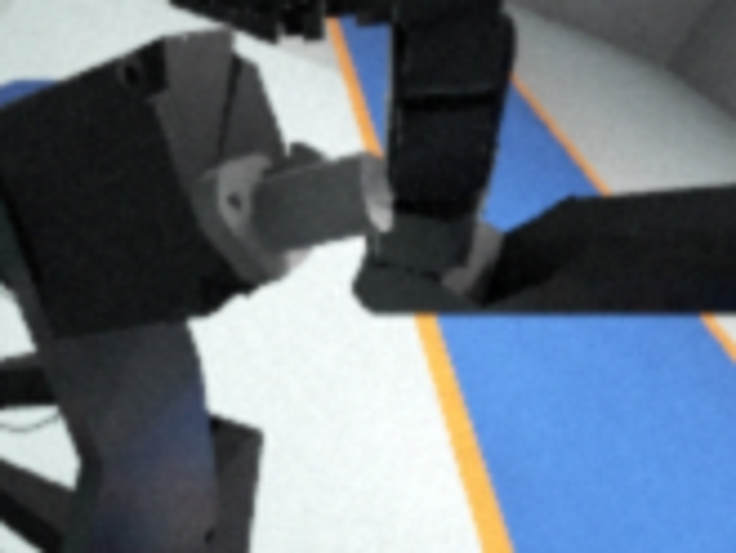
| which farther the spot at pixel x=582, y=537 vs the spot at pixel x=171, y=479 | the spot at pixel x=582, y=537 |
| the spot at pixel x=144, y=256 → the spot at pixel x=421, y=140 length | 57.9 cm |
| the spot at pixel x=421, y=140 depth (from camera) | 64.4 cm |
